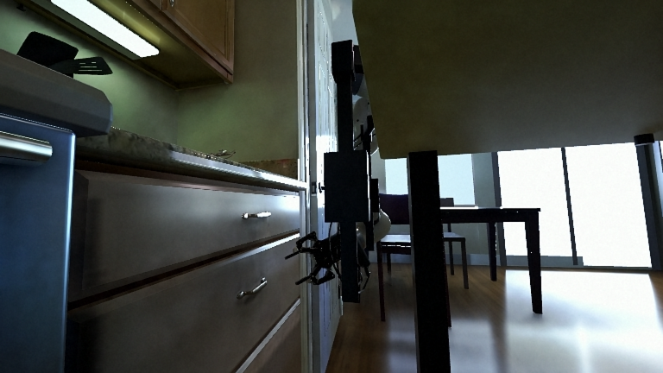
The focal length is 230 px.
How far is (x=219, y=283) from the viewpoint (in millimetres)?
449

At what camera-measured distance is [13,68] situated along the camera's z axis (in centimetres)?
15.2

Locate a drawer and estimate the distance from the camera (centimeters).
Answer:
(148, 233), 31.5 centimeters

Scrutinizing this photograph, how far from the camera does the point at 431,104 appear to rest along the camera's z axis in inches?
10.91

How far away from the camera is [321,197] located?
3.846 feet

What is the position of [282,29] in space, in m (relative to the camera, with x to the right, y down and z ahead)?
(-0.219, -0.703, 1.040)

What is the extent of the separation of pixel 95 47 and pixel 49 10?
0.145 m

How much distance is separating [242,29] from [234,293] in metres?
1.152

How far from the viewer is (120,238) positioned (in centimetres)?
28.1

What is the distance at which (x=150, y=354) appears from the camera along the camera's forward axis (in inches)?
12.28

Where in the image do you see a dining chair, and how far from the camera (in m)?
[403,246], 1.624 m

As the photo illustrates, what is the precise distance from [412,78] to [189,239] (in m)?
0.399

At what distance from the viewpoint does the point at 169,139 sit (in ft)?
3.549

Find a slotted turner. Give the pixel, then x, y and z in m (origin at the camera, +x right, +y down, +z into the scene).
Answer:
[59,66], at (-0.589, -0.260, 0.501)

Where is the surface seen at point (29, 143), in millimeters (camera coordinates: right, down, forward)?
(-188, -27, 144)

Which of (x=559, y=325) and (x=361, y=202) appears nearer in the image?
(x=361, y=202)

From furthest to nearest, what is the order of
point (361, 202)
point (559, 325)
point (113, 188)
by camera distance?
point (559, 325) > point (113, 188) > point (361, 202)

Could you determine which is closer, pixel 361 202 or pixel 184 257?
pixel 361 202

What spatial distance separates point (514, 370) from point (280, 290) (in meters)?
1.236

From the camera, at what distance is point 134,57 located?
877mm
